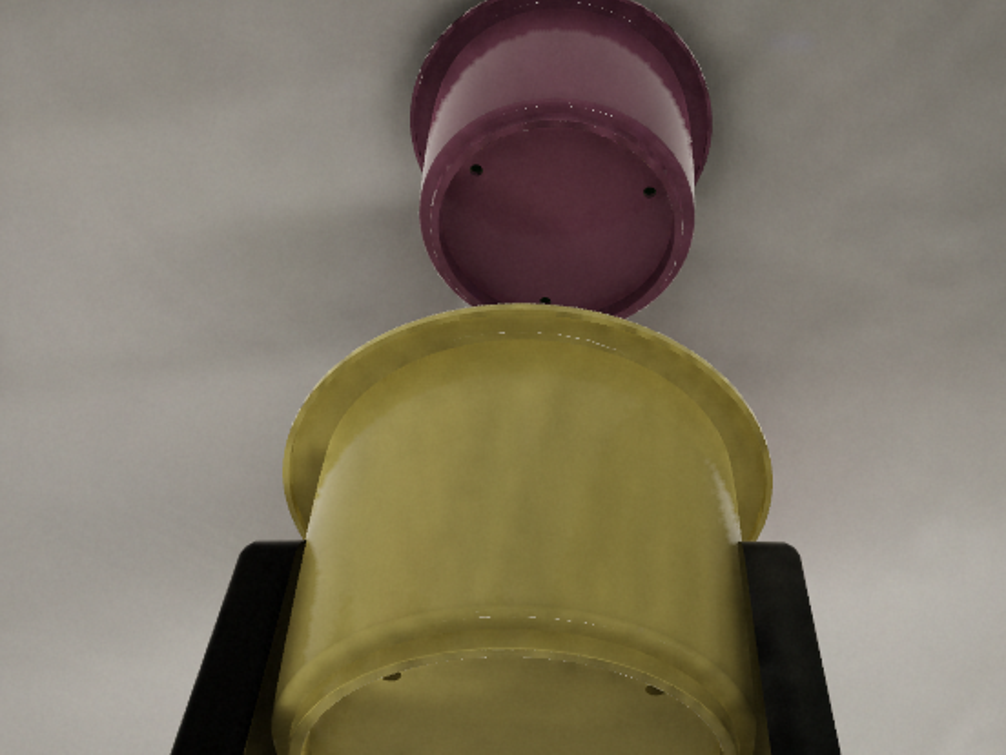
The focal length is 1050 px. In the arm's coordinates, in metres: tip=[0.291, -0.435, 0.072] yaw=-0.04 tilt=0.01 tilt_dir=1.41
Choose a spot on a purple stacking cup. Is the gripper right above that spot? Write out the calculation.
Purple stacking cup: pixel (613, 99)
Going straight down, the gripper lands at: (540, 249)
Gap right in the picture ≈ 0.013 m
Gap up in the picture ≈ 0.027 m
Picture right, in the arm's axes = (cos(yaw), sin(yaw)) = (cos(-0.04), sin(-0.04)) = (0.999, -0.040)
Picture up, in the arm's axes = (-sin(yaw), cos(yaw)) = (0.040, 0.999)
Move = gap right × picture right + gap up × picture up = 0.013 × (0.999, -0.040) + 0.027 × (0.040, 0.999) = (0.014, 0.026) m
New position = tip + move = (0.291, -0.435) + (0.014, 0.026) = (0.305, -0.409) m
Length of the move = √(0.014² + 0.026²) = 0.030 m
Lined up (within 0.02 m)? 0.030 ≥ 0.02, so no
